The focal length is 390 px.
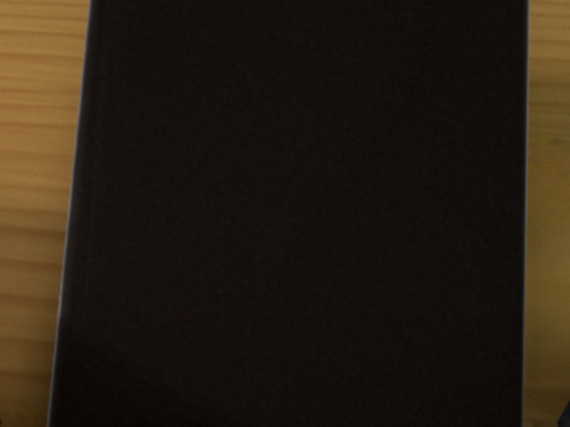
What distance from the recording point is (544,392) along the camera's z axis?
0.309ft

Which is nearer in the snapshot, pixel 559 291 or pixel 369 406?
pixel 369 406

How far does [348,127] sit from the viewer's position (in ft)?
0.22

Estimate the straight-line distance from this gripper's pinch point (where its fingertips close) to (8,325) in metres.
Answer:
0.07

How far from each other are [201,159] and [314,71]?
0.03m

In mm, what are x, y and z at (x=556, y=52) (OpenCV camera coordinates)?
(86, -51, 125)

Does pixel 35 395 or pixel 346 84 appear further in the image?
pixel 35 395

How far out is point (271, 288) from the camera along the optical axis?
6.6 centimetres

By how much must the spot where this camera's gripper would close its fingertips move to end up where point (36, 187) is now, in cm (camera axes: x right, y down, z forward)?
(-6.8, -2.4, 2.3)

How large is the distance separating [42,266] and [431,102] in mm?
100

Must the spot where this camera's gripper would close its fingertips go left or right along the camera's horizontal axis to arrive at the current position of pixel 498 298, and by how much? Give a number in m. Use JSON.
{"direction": "right", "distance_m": 0.037}

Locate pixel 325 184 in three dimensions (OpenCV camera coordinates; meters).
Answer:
(0.007, -0.005, 0.067)

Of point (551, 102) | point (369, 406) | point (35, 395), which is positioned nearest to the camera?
point (369, 406)

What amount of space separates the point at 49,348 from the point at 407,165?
0.305ft

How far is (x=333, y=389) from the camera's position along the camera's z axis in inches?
2.55

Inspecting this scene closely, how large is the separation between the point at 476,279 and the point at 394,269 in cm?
1.4

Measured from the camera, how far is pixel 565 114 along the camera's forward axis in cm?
11.8

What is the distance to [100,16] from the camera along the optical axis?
68mm

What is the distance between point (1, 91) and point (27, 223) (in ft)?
0.14

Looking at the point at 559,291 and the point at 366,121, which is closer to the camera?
the point at 366,121

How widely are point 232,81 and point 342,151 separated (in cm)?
2.3

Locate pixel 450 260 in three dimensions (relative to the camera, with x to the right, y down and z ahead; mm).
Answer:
(28, 8, 67)

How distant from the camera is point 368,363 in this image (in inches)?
2.57

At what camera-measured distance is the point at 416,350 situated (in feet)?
0.21

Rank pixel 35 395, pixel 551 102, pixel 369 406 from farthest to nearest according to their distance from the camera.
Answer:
pixel 551 102
pixel 35 395
pixel 369 406

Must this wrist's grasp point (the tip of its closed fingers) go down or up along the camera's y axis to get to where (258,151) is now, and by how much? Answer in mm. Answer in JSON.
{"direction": "up", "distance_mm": 28}

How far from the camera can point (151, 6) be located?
0.07m
